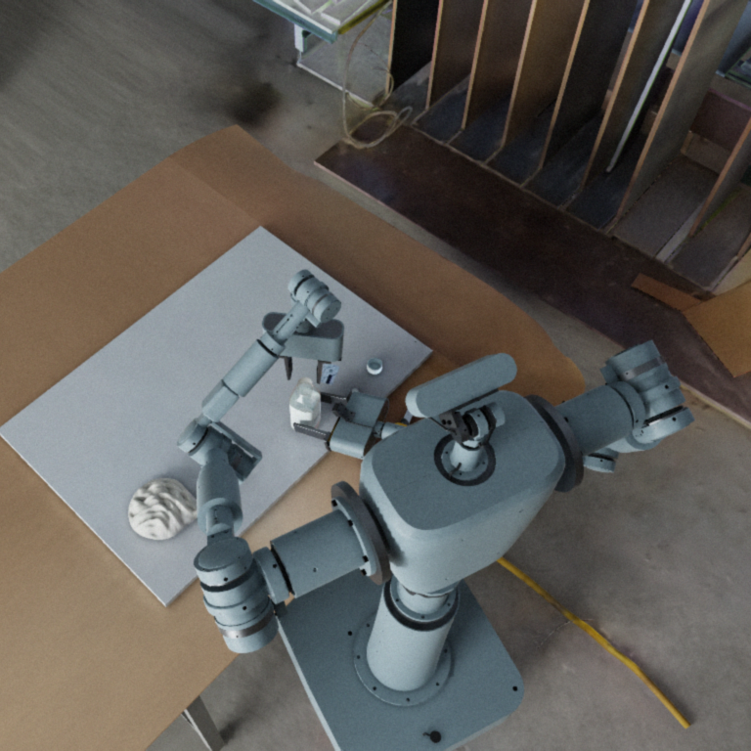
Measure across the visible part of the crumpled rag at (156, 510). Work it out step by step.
Physical span ≈ 14.6 cm
Edges: (134, 529), (185, 488)
Apparent span = √((185 - 134)² + (529 - 488)²) = 65 px
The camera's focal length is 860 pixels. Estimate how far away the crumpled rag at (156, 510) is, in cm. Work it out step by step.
Distance from the camera = focal length · physical span / apparent span = 860 · 14.6 / 65 = 193.2 cm
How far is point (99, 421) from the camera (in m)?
2.08
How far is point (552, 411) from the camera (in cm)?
133.5
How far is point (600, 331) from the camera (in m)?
3.16
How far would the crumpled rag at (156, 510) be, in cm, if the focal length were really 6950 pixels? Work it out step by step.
Distance from the camera = focal length · physical span / apparent span = 6950 · 14.6 / 65 = 1561.1 cm
